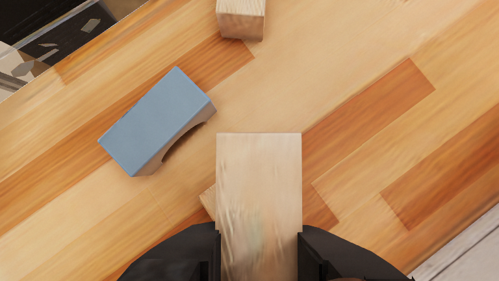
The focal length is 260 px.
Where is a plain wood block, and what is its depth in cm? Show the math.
Position in the image: (258, 196)
Edge pixels: (215, 206), (302, 206)
Apparent size = 302 - 215 = 87 px
Physical size ~ 2.9 cm
Distance from the camera = focal length * physical size / apparent size = 260 * 2.9 / 87 = 8.7 cm
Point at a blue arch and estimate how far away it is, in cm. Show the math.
Position in the image: (176, 105)
Edge pixels: (118, 163), (197, 86)
Apparent size = sqrt((197 - 118)**2 + (163 - 86)**2) = 110 px
Physical size ~ 6.1 cm
Distance from the camera = focal length * physical size / apparent size = 260 * 6.1 / 110 = 14.4 cm
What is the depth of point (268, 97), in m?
0.17
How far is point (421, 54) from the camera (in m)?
0.17
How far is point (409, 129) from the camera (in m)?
0.17
